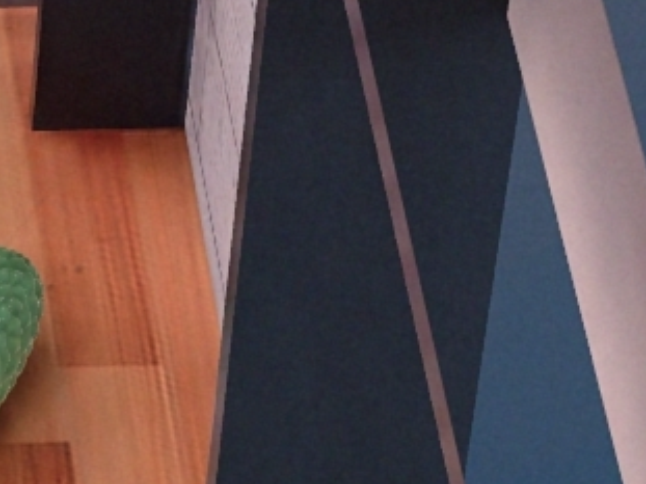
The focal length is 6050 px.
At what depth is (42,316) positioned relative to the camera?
1.738 metres

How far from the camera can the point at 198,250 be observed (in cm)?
176.5

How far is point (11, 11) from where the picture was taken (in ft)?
6.033

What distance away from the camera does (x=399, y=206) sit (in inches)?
46.56

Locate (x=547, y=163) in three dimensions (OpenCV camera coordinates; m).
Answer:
(0.048, -0.017, 1.309)

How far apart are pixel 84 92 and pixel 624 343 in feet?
1.881

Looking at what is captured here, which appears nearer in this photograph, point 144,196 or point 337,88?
point 337,88

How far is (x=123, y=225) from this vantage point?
177.1cm

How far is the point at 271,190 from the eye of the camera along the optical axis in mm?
1377

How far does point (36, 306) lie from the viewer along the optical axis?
1699mm

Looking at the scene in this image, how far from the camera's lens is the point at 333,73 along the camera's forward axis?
53.40 inches

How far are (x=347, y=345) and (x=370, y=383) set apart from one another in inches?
0.55

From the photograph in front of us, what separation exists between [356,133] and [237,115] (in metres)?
0.330

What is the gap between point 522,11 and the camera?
52.46 inches

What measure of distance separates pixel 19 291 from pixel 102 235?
0.077m

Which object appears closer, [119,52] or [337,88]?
[337,88]

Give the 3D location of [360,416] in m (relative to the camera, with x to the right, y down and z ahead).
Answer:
(0.009, 0.041, 1.429)

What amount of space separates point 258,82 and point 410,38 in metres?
0.035

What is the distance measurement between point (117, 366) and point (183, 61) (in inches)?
4.34

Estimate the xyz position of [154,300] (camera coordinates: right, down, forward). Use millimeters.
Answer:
(-49, 17, 1748)
